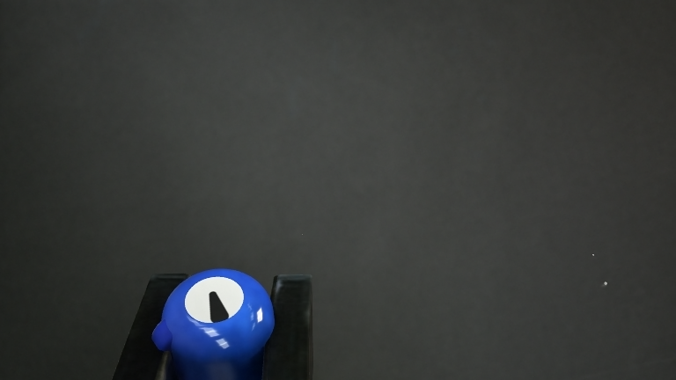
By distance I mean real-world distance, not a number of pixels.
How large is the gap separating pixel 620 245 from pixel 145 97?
0.715 feet

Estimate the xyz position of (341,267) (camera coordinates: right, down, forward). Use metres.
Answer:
(0.002, 0.033, 0.349)

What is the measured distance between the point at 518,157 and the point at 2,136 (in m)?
0.23

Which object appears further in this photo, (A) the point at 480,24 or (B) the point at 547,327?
(A) the point at 480,24

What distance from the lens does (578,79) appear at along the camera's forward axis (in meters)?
0.36

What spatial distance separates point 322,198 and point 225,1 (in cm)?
10.2

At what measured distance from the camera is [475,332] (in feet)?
1.12

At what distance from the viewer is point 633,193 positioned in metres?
0.35

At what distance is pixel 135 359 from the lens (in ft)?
0.40

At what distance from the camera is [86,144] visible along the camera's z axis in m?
0.36

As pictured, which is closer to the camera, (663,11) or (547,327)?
(547,327)

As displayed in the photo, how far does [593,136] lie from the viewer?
14.12 inches

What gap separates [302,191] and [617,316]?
0.14 m

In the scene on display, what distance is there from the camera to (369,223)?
352 mm

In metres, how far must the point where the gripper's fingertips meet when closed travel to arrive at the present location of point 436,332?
0.21

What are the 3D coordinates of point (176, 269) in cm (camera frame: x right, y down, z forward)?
(-6.9, 3.4, 34.9)

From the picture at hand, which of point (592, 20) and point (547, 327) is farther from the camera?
point (592, 20)

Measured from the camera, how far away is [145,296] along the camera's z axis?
0.445 ft

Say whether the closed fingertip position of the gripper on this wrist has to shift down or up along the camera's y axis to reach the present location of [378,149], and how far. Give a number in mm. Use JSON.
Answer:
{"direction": "up", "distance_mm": 41}

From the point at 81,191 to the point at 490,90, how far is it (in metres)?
0.19

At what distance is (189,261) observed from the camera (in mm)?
350

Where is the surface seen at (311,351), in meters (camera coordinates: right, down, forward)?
(-0.005, 0.029, 0.144)

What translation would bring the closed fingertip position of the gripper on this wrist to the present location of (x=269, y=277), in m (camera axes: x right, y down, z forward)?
(-0.011, 0.014, 0.201)

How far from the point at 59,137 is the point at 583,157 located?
23.1 centimetres

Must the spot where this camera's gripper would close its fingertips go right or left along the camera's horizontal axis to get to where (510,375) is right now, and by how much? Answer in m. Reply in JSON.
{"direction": "right", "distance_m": 0.091}
